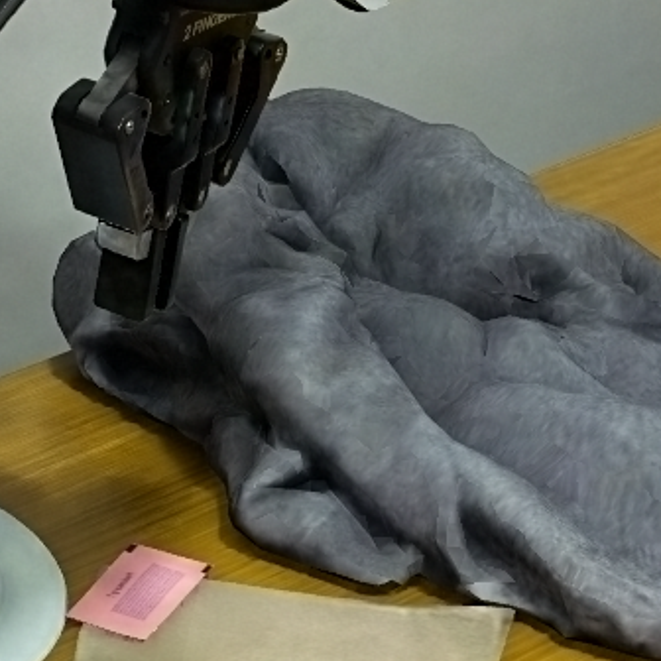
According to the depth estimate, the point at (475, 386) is 1.78 meters from the camera.
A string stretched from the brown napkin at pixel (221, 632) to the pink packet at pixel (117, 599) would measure 0.04 meters.
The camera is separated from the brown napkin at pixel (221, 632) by 1.67 meters.
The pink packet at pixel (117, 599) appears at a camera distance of 1.68 meters.
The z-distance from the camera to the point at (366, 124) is 1.89 meters.
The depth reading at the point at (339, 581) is 1.71 meters.
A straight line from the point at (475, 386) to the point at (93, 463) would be 0.16 meters long.
